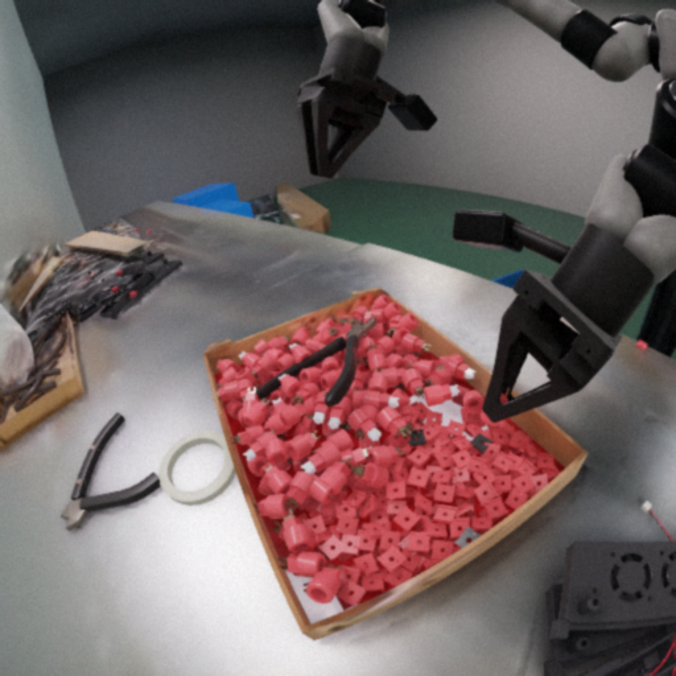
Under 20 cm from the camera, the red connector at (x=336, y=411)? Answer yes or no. no
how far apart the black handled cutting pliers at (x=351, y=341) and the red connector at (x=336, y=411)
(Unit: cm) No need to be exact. about 7 cm
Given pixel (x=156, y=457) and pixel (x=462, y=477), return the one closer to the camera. pixel (x=462, y=477)
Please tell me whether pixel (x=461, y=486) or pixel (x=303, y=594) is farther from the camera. pixel (x=461, y=486)
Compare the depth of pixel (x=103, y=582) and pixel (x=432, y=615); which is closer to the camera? pixel (x=432, y=615)
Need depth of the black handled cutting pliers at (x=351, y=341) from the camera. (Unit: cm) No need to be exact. about 32 cm
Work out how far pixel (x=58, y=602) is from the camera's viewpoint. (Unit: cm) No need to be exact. about 16 cm
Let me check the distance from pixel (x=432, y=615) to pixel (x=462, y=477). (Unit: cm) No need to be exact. about 10 cm
